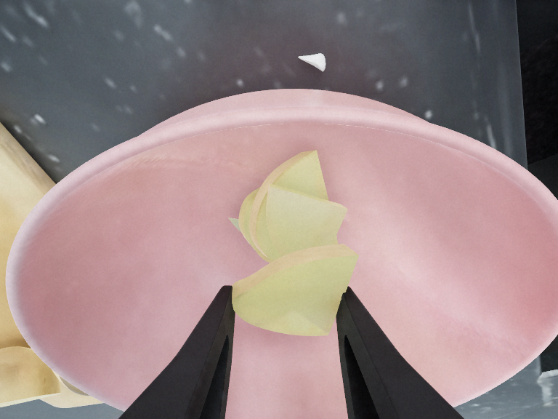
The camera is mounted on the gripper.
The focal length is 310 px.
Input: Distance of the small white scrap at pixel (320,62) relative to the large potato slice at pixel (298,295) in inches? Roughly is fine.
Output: 3
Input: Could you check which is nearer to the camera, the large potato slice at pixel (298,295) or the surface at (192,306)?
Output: large potato slice at pixel (298,295)
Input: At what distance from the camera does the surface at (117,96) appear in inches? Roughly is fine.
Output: 5
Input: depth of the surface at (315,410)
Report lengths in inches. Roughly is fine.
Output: 6
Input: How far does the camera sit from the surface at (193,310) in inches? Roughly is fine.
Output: 6
